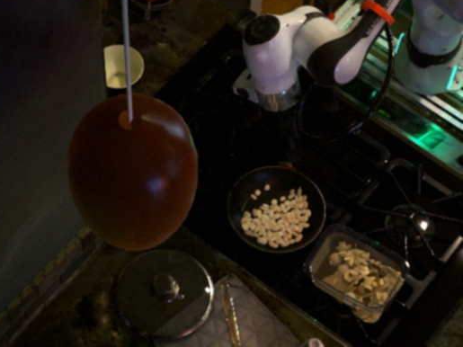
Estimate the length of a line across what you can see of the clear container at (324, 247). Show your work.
Actual size ≈ 18.7 cm
Edges: (313, 246), (397, 293)
Size in the image = √((397 - 313)² + (293 - 246)²) = 96 px
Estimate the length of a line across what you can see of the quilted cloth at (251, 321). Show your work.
Actual size ≈ 7.6 cm
Edges: (238, 334), (266, 307)
Size in the image = √((266 - 238)² + (334 - 307)²) = 39 px
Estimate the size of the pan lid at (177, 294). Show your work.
Actual size ≈ 18.9 cm
Edges: (114, 294), (213, 294)
Size in the image = 213 - 114 = 99 px
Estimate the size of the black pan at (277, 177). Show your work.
Actual size ≈ 19.6 cm
Edges: (238, 235), (314, 183)
Size in the image = √((314 - 238)² + (235 - 183)²) = 92 px
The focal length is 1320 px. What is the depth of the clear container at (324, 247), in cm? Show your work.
Distance = focal length · actual size / size in the image = 1320 · 18.7 / 96 = 257.1 cm
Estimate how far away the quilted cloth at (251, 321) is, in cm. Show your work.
Distance = focal length · actual size / size in the image = 1320 · 7.6 / 39 = 257.2 cm
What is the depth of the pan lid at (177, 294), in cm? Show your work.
Distance = focal length · actual size / size in the image = 1320 · 18.9 / 99 = 252.0 cm
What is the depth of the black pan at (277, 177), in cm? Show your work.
Distance = focal length · actual size / size in the image = 1320 · 19.6 / 92 = 281.2 cm
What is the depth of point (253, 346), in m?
2.455
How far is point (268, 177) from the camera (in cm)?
275.9
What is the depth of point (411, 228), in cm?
275.0
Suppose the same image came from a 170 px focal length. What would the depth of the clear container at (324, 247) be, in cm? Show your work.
Distance = focal length · actual size / size in the image = 170 · 18.7 / 96 = 33.1 cm
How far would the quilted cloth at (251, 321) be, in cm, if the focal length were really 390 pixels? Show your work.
Distance = focal length · actual size / size in the image = 390 · 7.6 / 39 = 76.0 cm
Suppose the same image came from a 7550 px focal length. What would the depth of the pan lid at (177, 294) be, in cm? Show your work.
Distance = focal length · actual size / size in the image = 7550 · 18.9 / 99 = 1441.4 cm
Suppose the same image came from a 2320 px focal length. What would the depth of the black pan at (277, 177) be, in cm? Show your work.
Distance = focal length · actual size / size in the image = 2320 · 19.6 / 92 = 494.3 cm
